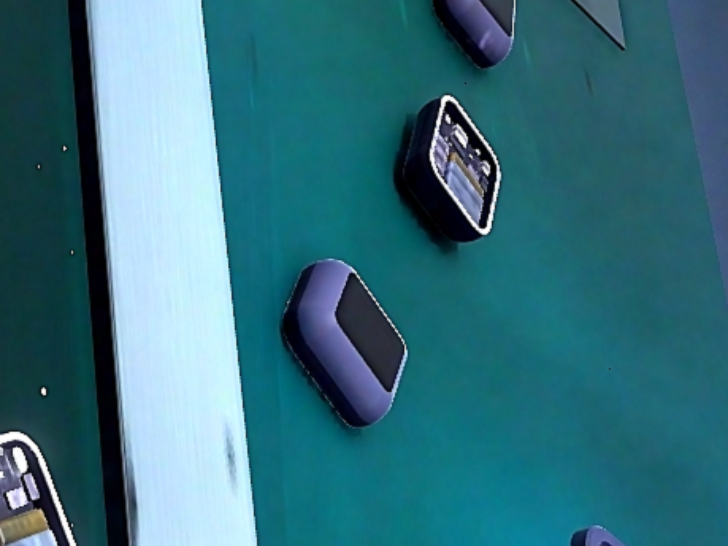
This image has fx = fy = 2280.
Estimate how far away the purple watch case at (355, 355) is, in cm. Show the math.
Real span ≈ 4.7 cm
Edges: (298, 276), (391, 406)
Span in the image = √((391 − 298)² + (406 − 276)²) = 160 px
Depth = focal length × real span ÷ span in the image = 2280 × 4.7 ÷ 160 = 67.0 cm
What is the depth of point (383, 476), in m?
0.68
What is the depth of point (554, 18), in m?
0.91
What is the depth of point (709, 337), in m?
0.93
